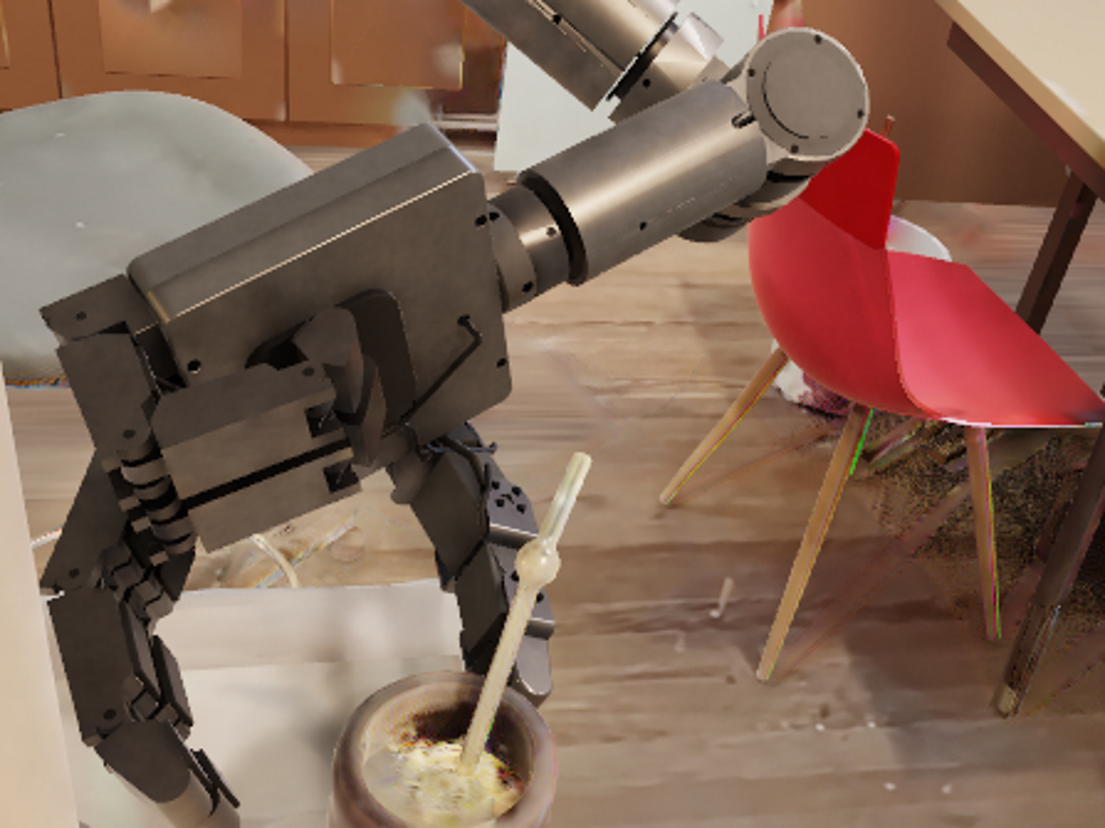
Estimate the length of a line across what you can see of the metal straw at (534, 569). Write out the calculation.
Actual size ≈ 11.1 cm
Endpoints: (466, 775), (574, 452)
Size in pixels = √((574 − 466)² + (775 − 452)²) = 341 px
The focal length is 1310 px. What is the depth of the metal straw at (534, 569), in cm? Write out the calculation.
Depth = focal length × actual size / size in pixels = 1310 × 11.1 / 341 = 42.6 cm
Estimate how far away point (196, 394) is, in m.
0.399
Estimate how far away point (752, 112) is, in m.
0.538
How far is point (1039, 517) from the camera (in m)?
2.173
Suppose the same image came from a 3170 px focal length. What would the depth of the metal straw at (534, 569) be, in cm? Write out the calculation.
Depth = focal length × actual size / size in pixels = 3170 × 11.1 / 341 = 103.2 cm
